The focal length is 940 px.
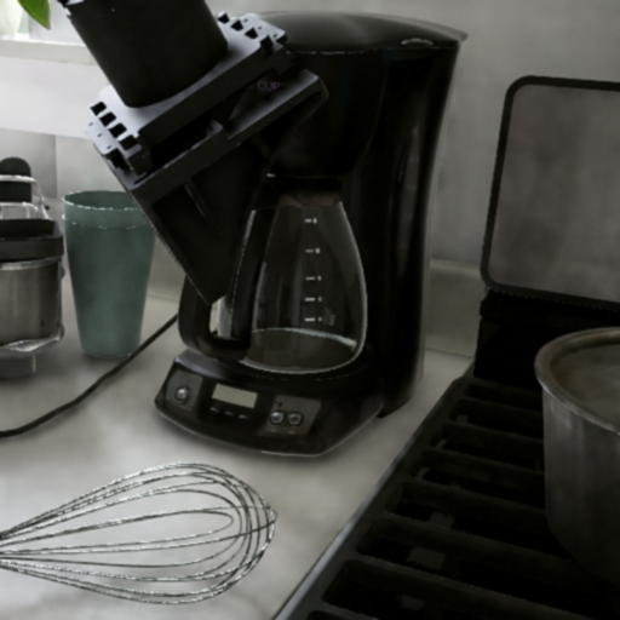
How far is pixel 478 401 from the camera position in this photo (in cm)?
74.7

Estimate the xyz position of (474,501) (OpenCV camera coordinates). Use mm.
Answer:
(104, 122, 601)

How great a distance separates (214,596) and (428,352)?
468 millimetres

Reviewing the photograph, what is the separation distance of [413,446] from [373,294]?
0.694 ft

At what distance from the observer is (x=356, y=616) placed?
1.572 feet

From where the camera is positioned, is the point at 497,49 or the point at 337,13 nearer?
the point at 337,13

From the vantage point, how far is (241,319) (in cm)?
74.9

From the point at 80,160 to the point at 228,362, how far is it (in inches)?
17.36

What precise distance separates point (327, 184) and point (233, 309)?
0.408 ft

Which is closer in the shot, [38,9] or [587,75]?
[587,75]

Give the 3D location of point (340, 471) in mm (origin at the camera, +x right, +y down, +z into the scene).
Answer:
(23, 120, 699)

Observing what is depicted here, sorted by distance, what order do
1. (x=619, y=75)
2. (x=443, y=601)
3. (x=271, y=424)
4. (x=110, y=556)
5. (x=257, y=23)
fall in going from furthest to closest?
(x=619, y=75)
(x=271, y=424)
(x=110, y=556)
(x=443, y=601)
(x=257, y=23)

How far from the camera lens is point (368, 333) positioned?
853 mm

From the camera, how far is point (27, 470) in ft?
2.212

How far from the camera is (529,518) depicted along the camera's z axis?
0.589 m

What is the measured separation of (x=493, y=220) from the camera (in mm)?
777

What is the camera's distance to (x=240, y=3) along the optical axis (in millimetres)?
978

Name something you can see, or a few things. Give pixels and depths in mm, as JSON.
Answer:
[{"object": "metal whisk", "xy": [74, 506], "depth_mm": 528}, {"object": "green cup", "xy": [119, 267], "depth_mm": 846}]
